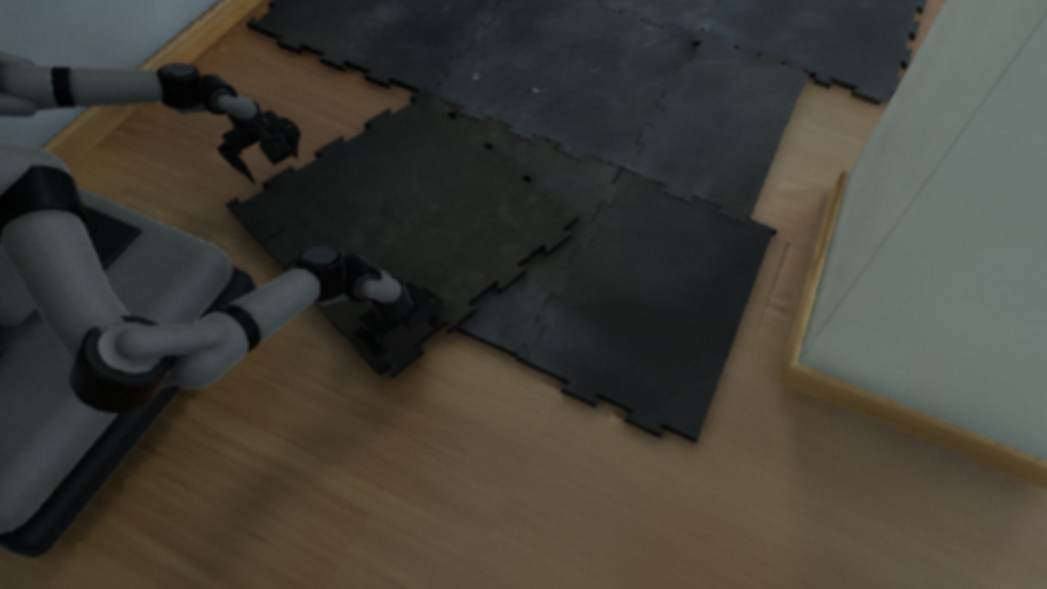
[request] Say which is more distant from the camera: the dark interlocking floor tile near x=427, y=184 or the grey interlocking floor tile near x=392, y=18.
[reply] the grey interlocking floor tile
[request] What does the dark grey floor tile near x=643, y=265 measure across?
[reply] 0.32 m
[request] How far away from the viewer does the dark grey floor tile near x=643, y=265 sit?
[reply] 1.39 m
